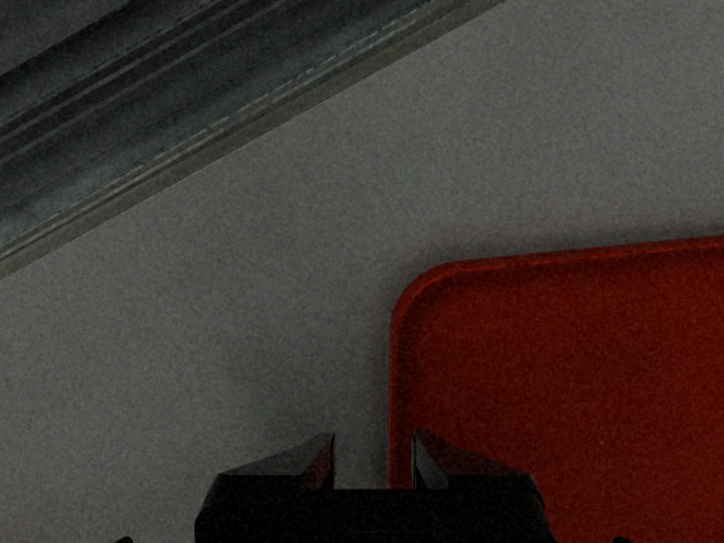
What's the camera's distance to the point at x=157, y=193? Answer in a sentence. Seen from the camera, the point at x=157, y=193 lies at a depth of 18.1 cm.
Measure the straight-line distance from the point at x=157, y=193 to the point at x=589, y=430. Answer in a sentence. The 3D distance between the point at x=157, y=193 and the point at x=589, y=430 comes to 19.4 cm.
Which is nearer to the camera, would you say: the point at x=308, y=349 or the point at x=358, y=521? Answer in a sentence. In the depth comparison of the point at x=308, y=349 and the point at x=358, y=521, the closer one is the point at x=358, y=521.
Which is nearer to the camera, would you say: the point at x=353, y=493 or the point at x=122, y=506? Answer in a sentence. From the camera's viewpoint, the closer of the point at x=353, y=493 and the point at x=122, y=506 is the point at x=353, y=493.
